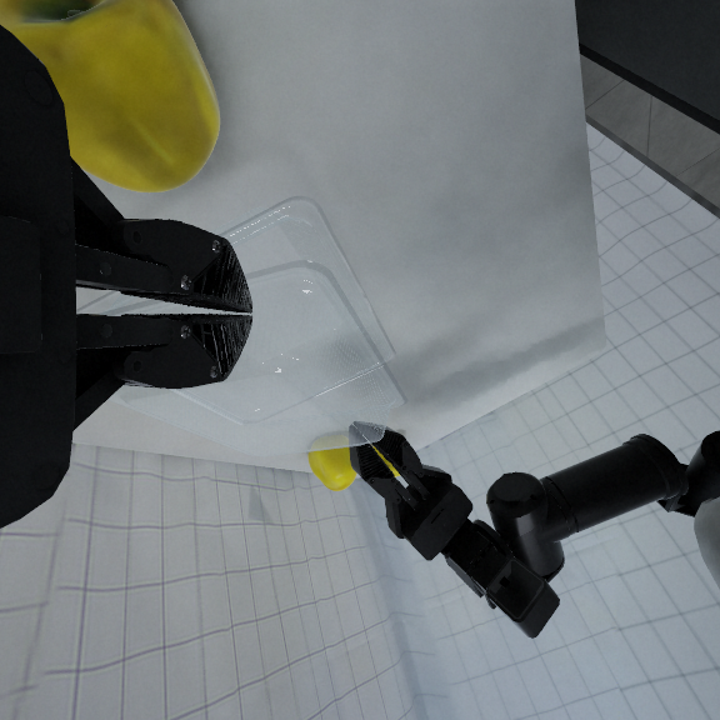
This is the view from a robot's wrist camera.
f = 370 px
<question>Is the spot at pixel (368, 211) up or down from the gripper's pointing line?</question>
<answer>Up</answer>
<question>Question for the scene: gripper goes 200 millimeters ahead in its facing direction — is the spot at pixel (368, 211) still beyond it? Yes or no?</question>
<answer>No</answer>
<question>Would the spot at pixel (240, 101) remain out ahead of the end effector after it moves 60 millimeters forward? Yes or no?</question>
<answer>No</answer>
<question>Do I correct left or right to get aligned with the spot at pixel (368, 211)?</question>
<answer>Right</answer>
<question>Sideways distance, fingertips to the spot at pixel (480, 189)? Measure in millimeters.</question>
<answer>Right by 145 millimeters</answer>
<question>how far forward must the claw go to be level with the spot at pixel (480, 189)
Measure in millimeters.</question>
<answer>About 148 millimeters</answer>
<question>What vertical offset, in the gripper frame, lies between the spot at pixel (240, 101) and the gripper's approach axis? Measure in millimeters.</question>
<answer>Up by 123 millimeters</answer>
